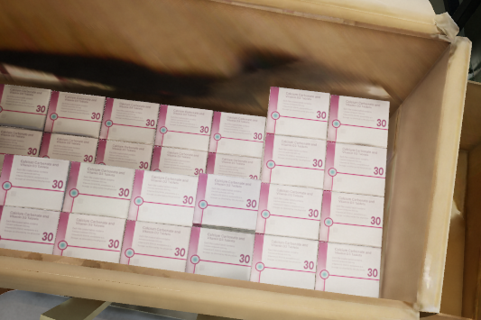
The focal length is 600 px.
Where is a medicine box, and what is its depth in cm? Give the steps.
Location: (83, 196)
Edge pixels: (66, 186), (131, 194)
Span in pixels = √((131 - 66)² + (194 - 186)²) = 65 px
Actual span ≈ 6.2 cm
Distance = focal length · actual span / span in pixels = 600 · 6.2 / 65 = 57.2 cm
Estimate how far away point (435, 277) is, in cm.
44.5
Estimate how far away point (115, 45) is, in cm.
58.7
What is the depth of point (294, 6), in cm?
49.0
